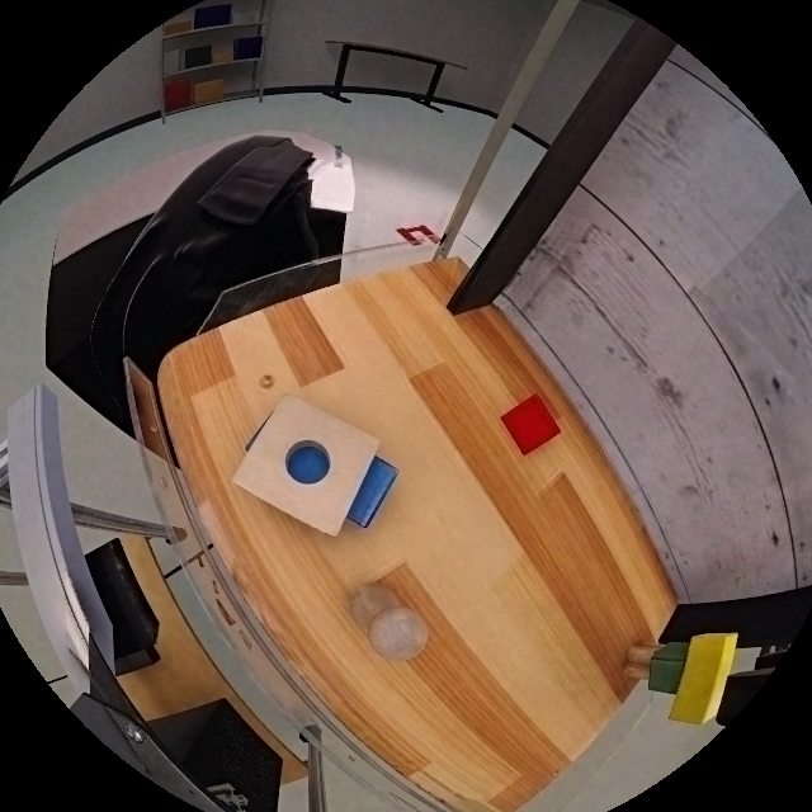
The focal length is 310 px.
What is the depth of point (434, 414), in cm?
18.1
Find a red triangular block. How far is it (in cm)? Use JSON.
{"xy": [533, 433], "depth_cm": 18.2}
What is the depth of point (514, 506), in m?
0.169
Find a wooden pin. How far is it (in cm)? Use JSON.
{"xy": [406, 640], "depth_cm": 7.6}
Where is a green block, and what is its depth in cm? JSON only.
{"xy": [652, 660], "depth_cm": 11.3}
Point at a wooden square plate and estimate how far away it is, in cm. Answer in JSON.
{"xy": [338, 492], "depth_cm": 11.2}
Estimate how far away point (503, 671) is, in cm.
12.4
